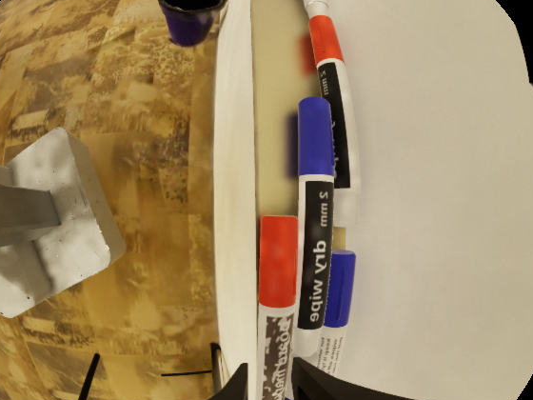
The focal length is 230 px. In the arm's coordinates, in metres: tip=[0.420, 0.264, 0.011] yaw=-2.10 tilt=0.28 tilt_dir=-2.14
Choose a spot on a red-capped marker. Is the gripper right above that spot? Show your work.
Red-capped marker: pixel (272, 377)
Spot straight below the gripper: (263, 360)
Gap right in the image ≈ 0.004 m
Gap up in the image ≈ -0.011 m
Image right, in the arm's axes = (cos(yaw), sin(yaw)) = (cos(-2.10), sin(-2.10)) = (-0.505, -0.863)
Image up, in the arm's axes = (-sin(yaw), cos(yaw)) = (0.863, -0.505)
Move = gap right · image right + gap up · image up = 0.004 · (-0.505, -0.863) + (-0.011) · (0.863, -0.505) = (-0.012, 0.002) m
Target = tip + move = (0.420, 0.264) + (-0.012, 0.002) = (0.408, 0.266) m
Distance to move = √((-0.012)² + 0.002²) = 0.012 m
Lined up (within 0.02 m)? 0.012 < 0.02, so yes
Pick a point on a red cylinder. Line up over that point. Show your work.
Red cylinder: pixel (284, 280)
Spot straight below the gripper: (263, 360)
Gap right in the image ≈ 0.007 m
Gap up in the image ≈ 0.044 m
Image right, in the arm's axes = (cos(yaw), sin(yaw)) = (cos(-2.10), sin(-2.10)) = (-0.505, -0.863)
Image up, in the arm's axes = (-sin(yaw), cos(yaw)) = (0.863, -0.505)
Move = gap right · image right + gap up · image up = 0.007 · (-0.505, -0.863) + 0.044 · (0.863, -0.505) = (0.034, -0.028) m
Target = tip + move = (0.420, 0.264) + (0.034, -0.028) = (0.454, 0.236) m
Distance to move = √(0.034² + (-0.028)²) = 0.044 m
Lined up before the move (within 0.02 m)? 0.044 ≥ 0.02, so no
